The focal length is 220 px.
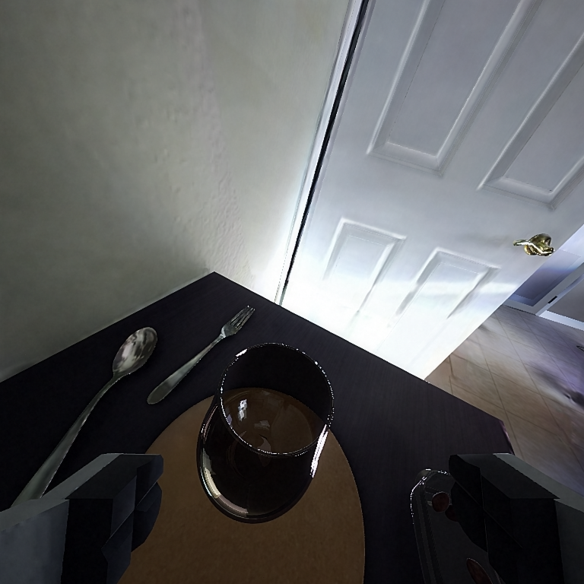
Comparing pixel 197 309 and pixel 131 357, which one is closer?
pixel 131 357

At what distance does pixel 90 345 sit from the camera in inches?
9.72

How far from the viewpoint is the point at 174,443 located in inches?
7.36

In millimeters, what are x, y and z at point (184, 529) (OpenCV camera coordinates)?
(-73, 162, 151)

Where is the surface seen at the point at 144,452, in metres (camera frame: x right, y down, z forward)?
(-0.124, 0.135, 0.186)

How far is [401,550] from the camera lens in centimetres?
17.6

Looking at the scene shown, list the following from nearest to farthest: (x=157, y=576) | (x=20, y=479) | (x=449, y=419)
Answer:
(x=157, y=576)
(x=20, y=479)
(x=449, y=419)

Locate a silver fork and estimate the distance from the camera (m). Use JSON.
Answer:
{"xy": [172, 384], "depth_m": 0.229}

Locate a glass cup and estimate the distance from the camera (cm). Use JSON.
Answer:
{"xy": [287, 430], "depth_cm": 20.3}

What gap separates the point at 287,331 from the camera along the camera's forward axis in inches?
13.30

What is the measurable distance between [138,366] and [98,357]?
0.046 metres

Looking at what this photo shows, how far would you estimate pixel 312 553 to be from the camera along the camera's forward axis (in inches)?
6.15

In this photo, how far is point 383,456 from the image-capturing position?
22.8 centimetres

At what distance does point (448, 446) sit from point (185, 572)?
0.271m

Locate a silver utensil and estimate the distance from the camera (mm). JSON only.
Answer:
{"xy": [128, 356], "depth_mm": 245}

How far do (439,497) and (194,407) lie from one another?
240mm

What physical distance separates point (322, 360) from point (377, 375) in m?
0.081

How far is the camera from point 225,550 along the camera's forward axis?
148mm

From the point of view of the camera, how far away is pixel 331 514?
0.574 feet

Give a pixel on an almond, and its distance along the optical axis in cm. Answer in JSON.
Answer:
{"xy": [482, 575], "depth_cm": 16.8}

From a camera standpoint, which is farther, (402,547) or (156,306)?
(156,306)
